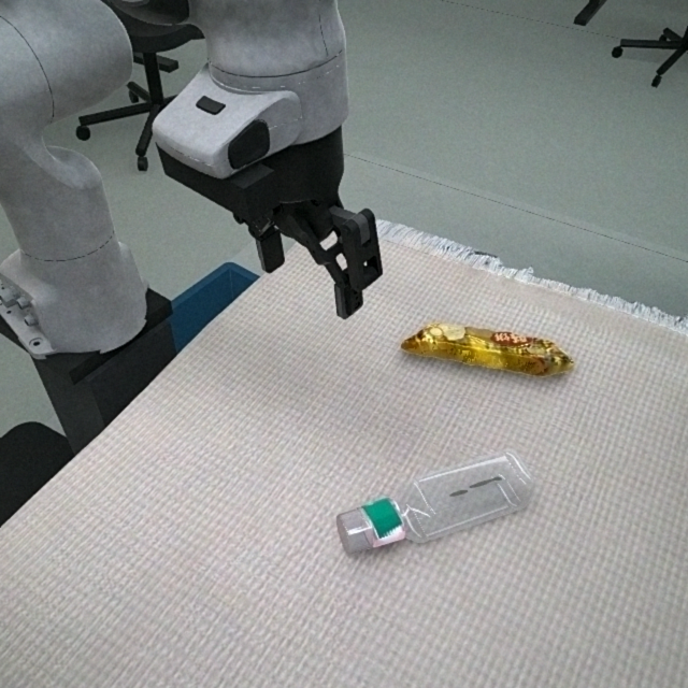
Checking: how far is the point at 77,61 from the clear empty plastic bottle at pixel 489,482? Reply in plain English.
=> Straight-line distance, the point at 77,61 to the clear empty plastic bottle at pixel 489,482: 59.0 centimeters.
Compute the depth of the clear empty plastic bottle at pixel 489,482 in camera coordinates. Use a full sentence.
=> Measured from the camera, the clear empty plastic bottle at pixel 489,482 is 67.7 centimeters away.
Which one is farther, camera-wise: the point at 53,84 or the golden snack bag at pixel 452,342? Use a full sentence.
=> Looking at the point at 53,84 and the golden snack bag at pixel 452,342, the one further back is the golden snack bag at pixel 452,342.
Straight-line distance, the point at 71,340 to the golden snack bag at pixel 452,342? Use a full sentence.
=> Taking depth into account, the point at 71,340 and the golden snack bag at pixel 452,342 are 48.5 centimeters apart.
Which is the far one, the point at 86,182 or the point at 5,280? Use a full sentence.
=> From the camera's viewpoint, the farther of the point at 86,182 and the point at 5,280 is the point at 5,280.
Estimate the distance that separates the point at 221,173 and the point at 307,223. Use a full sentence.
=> The estimated distance from the point at 307,223 to the point at 221,173 is 10.9 centimeters.
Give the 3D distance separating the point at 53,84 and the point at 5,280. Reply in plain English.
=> Straight-line distance, the point at 53,84 to the point at 5,280: 31.9 centimeters.
